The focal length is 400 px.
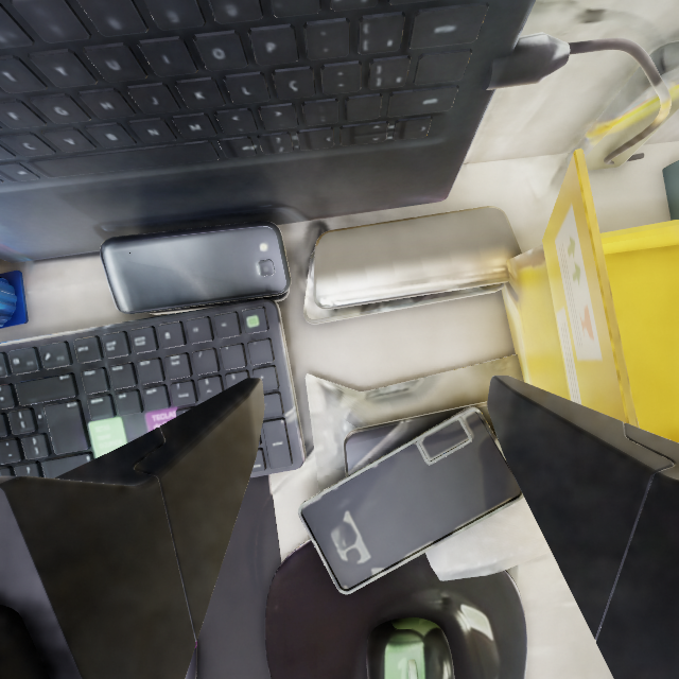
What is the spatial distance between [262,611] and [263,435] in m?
0.131

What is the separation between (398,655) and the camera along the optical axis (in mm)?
262

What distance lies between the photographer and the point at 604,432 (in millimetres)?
70

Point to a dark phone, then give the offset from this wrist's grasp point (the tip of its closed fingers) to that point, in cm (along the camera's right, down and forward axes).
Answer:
[138,275], offset (-15.0, -6.0, 16.7)

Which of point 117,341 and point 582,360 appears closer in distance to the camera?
point 582,360

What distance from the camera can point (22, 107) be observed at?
6.25 inches

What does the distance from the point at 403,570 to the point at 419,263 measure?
222 millimetres

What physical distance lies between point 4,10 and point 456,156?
0.200m

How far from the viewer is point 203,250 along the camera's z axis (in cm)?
27.2

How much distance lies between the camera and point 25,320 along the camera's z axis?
1.006 feet

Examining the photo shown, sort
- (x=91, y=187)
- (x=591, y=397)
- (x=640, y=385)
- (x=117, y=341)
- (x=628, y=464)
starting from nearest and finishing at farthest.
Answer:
(x=628, y=464), (x=591, y=397), (x=91, y=187), (x=117, y=341), (x=640, y=385)

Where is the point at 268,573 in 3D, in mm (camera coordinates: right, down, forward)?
(-52, 172, 292)

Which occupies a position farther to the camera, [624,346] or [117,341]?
[624,346]

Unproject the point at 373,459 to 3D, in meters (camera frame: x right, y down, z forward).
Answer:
(0.024, 0.085, 0.281)

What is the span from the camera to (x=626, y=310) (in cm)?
30.2

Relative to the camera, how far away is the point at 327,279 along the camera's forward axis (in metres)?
0.286

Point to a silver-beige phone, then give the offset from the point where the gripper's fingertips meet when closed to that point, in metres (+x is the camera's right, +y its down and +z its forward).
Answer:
(365,254), offset (0.009, -0.077, 0.177)

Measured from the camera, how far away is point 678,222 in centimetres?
21.9

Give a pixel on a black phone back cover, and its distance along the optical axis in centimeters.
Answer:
[397,505], 27.0 centimeters

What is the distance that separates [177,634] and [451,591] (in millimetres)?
281
